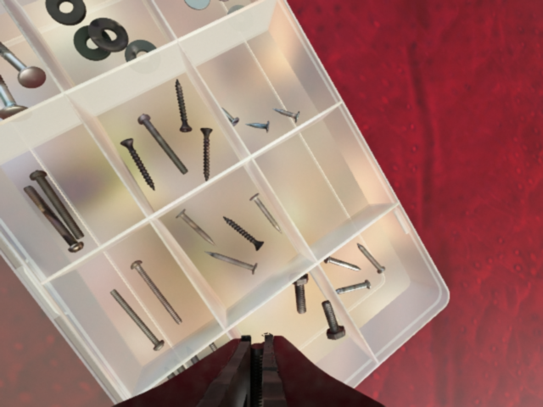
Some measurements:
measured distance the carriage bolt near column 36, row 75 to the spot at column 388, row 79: 18.6 cm.
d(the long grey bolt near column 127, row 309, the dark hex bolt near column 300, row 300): 8.6 cm.
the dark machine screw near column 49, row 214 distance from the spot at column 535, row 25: 33.2 cm.
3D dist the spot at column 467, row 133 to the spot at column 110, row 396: 24.7 cm.
